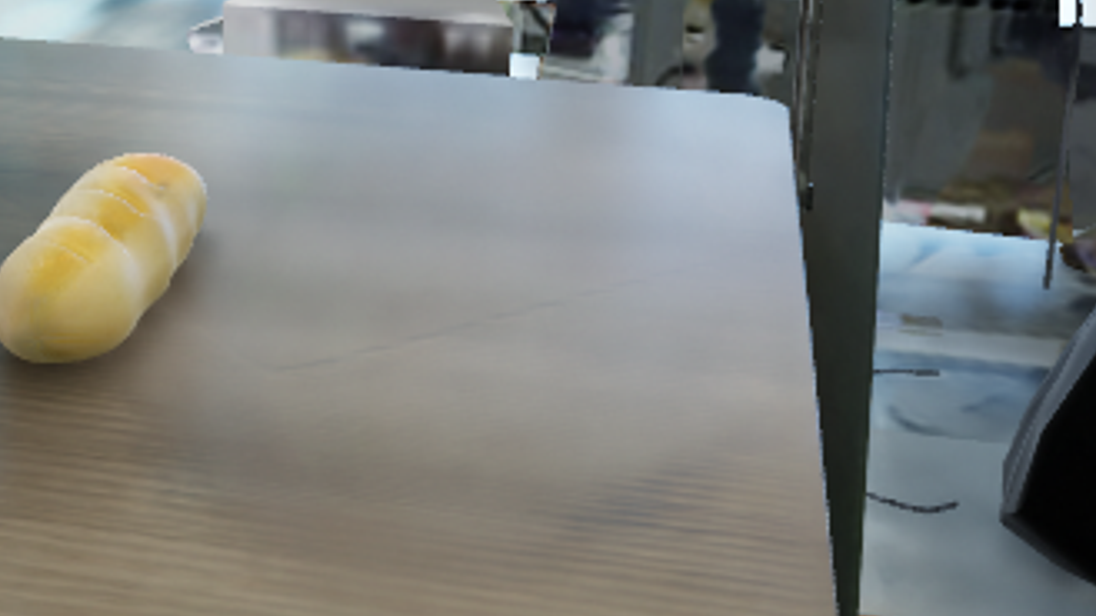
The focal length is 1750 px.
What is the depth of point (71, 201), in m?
0.414
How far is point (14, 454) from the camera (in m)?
0.339
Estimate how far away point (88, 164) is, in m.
0.514
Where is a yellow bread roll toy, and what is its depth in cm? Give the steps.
Pixel: (94, 234)
Edge pixels: (50, 213), (149, 303)
Size in pixels = √((149 - 50)² + (303 - 213)²) = 134 px
Real size ≈ 3.1 cm
Depth = focal length · real size / size in pixels = 1750 · 3.1 / 134 = 40.5 cm
